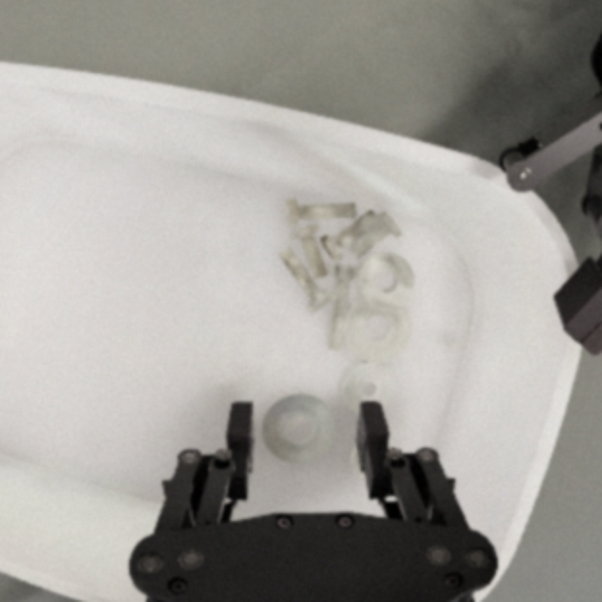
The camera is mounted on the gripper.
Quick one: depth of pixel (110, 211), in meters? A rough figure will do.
0.19 m.
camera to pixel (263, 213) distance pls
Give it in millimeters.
196 mm.
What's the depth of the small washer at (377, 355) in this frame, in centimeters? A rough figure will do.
20 cm.
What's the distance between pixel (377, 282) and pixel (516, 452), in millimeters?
82 mm.
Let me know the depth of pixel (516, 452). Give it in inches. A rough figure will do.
6 in.
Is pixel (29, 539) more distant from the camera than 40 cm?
Nope.
